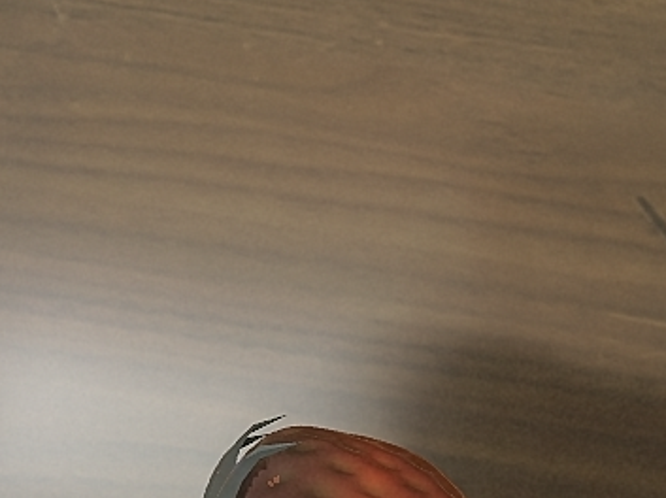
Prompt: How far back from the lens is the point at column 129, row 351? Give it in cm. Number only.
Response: 19.9

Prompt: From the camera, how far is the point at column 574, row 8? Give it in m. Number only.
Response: 0.206

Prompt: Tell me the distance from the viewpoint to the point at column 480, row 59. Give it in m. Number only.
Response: 0.205

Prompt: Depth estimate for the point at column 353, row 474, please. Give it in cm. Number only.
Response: 8.5

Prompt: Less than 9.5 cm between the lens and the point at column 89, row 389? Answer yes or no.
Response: no

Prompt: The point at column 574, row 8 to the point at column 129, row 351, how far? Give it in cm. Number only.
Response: 14.1

